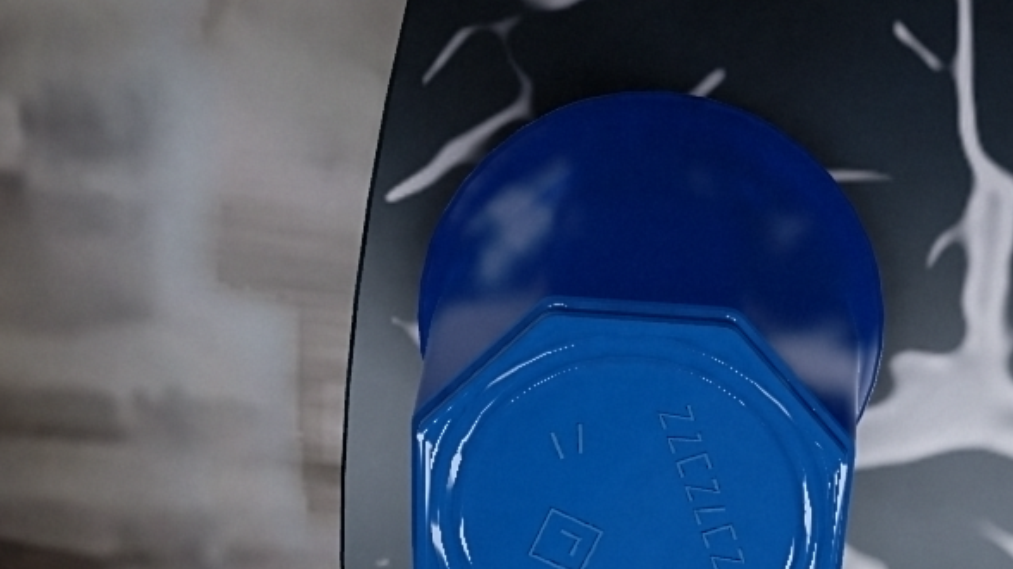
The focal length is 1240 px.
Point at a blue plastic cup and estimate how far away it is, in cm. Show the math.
Location: (590, 264)
Edges: (419, 385), (864, 413)
Size in the image = sqrt((864 - 419)^2 + (413 - 385)^2) = 446 px
True size: about 4.8 cm
Depth = focal length * true size / size in the image = 1240 * 4.8 / 446 = 13.3 cm
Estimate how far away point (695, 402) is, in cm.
12.5
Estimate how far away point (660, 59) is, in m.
0.188
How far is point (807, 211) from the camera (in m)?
0.180
